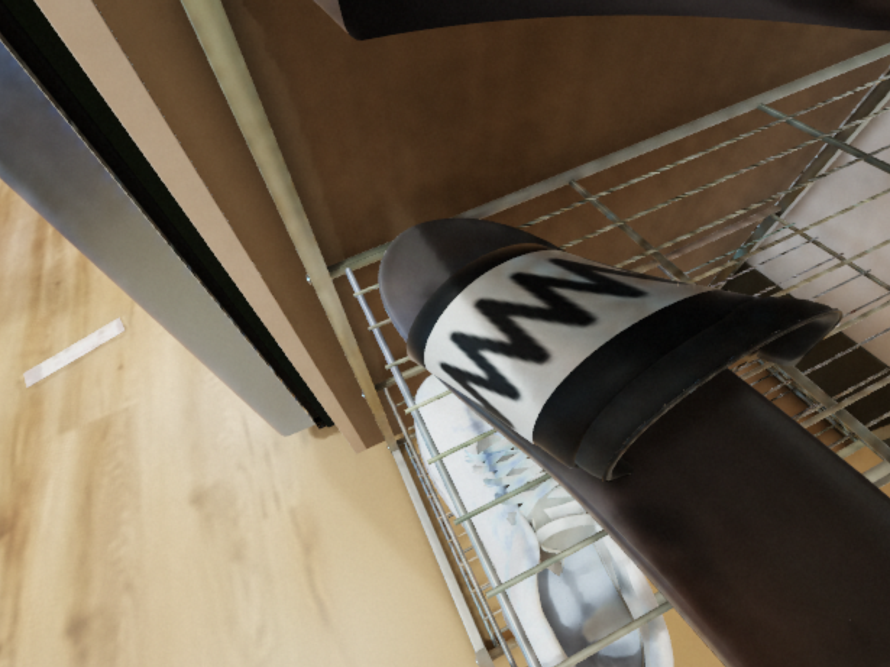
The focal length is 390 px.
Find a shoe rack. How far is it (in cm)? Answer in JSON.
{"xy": [870, 109], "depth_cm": 41.4}
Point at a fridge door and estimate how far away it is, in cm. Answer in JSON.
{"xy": [25, 120], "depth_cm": 20.0}
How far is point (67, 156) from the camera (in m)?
0.22
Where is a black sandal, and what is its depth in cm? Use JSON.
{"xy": [808, 601], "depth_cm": 13.8}
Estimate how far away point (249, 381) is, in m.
0.43
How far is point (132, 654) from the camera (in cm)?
51.7
